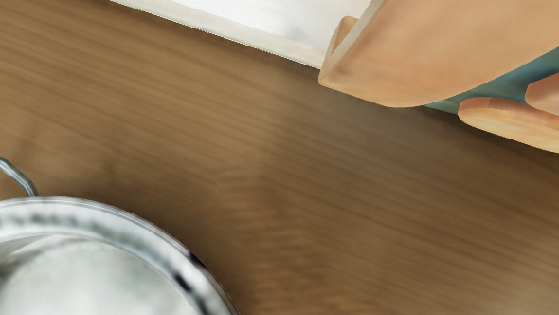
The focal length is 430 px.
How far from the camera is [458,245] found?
0.131 m

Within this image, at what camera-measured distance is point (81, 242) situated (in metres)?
0.121

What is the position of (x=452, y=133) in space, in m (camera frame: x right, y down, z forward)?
(0.051, -0.007, 0.134)

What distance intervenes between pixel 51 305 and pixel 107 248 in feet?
0.075

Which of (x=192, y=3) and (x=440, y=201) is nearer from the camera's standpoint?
(x=192, y=3)

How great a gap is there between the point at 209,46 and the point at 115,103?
0.033 meters

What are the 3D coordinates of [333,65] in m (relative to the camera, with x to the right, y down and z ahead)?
(0.009, -0.016, 0.077)

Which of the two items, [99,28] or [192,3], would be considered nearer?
[192,3]

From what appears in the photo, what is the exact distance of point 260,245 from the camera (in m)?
0.127

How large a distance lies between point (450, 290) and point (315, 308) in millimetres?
40

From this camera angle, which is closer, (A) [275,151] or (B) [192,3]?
(B) [192,3]

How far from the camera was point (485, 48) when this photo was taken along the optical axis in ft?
0.163

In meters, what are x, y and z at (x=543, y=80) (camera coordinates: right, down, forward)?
(0.052, -0.015, 0.091)

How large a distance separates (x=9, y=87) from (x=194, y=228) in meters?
0.069

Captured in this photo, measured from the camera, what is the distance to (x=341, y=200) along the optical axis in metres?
0.130

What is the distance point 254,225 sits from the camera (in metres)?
0.128

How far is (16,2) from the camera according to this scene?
128mm

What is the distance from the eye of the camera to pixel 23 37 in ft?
0.418

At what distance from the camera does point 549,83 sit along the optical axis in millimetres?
89

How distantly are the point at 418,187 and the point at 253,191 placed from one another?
0.161ft

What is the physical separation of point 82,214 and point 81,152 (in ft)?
0.128
